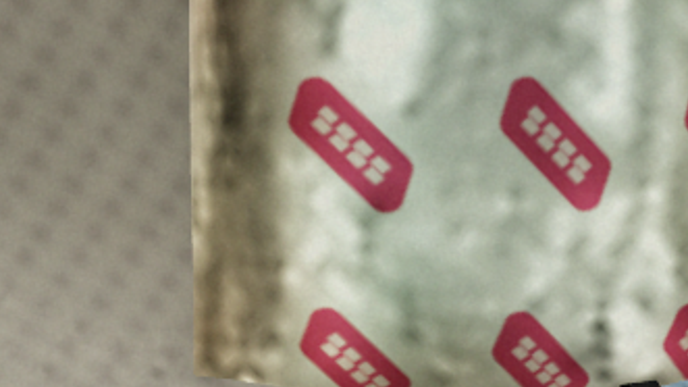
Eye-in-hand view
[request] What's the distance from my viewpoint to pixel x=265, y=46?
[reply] 13.6 cm
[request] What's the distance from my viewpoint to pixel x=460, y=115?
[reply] 12.5 cm
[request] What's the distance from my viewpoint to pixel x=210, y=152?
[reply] 14.7 cm
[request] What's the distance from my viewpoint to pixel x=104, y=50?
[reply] 22.0 cm
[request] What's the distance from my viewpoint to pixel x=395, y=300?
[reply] 13.2 cm
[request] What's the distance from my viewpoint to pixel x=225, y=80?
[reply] 14.3 cm
